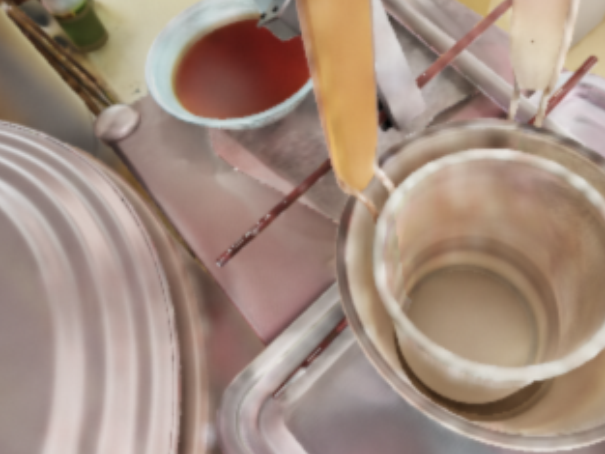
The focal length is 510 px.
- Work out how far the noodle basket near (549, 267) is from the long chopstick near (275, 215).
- Approximately 17.7 cm.
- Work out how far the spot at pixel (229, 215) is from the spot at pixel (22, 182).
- Approximately 15.6 cm.
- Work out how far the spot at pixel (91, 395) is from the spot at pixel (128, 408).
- Approximately 2.2 cm.
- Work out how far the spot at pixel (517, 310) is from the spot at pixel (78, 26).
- Approximately 172.2 cm.
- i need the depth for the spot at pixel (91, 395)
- Approximately 31.9 cm.
